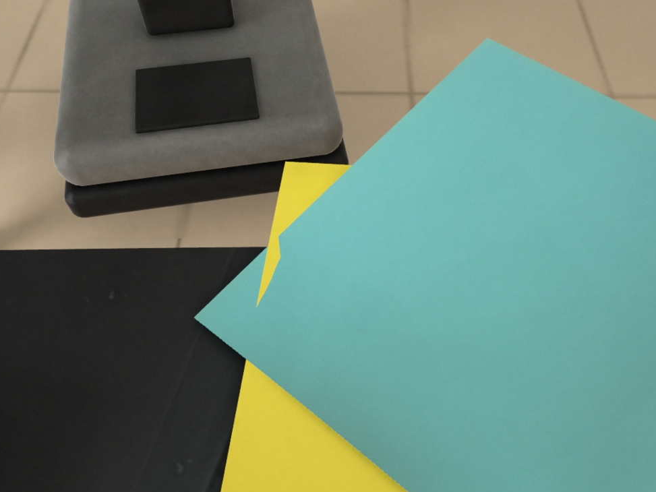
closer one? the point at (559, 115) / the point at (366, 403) the point at (366, 403)
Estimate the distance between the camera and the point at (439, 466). about 205 mm
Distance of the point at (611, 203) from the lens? about 264 mm
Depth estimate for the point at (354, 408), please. about 217 mm
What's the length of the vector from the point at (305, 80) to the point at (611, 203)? about 875 mm
